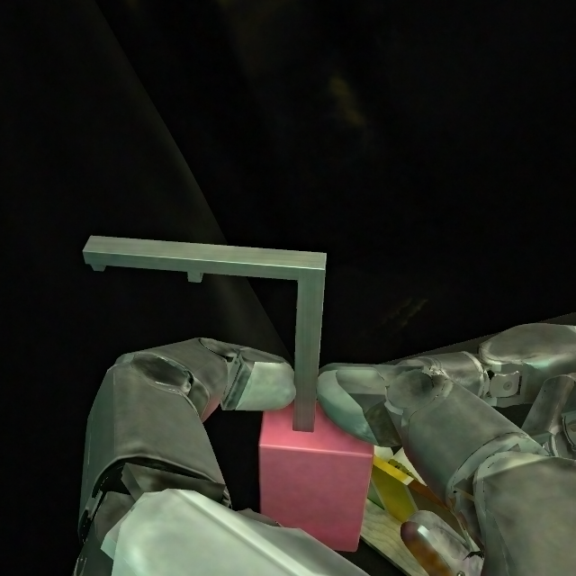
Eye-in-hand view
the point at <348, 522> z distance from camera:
8in
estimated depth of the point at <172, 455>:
4in
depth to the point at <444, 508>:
19in
